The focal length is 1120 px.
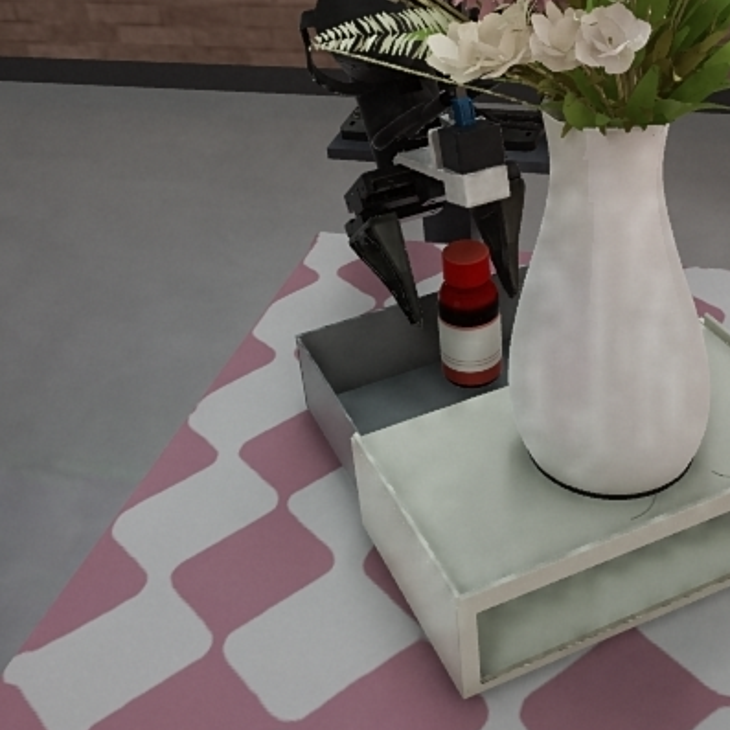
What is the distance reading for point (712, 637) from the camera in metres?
0.603

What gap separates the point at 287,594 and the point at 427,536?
0.369 feet

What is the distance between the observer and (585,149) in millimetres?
498

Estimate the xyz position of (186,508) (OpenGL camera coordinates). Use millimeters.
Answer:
(-113, -90, -724)

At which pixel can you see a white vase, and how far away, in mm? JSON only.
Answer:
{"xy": [618, 319], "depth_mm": 535}

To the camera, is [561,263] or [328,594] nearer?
[561,263]

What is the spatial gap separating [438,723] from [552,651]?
0.072 meters

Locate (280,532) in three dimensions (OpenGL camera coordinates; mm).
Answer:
(-52, -102, -698)

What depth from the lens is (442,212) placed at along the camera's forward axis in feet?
3.686

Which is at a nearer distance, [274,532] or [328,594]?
[328,594]

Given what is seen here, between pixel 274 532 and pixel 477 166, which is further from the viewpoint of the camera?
pixel 274 532

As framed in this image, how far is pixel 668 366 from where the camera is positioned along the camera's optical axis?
1.798 feet

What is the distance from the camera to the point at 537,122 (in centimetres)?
105.2

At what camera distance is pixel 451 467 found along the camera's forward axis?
62.7cm

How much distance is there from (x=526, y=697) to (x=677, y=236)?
194.2 cm

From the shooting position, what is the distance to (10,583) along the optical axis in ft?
5.811

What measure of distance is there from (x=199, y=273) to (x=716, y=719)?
200.4 centimetres

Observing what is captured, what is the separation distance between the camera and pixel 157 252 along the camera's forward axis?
8.358 feet

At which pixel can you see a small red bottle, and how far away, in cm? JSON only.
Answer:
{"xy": [464, 315], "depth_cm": 74.0}
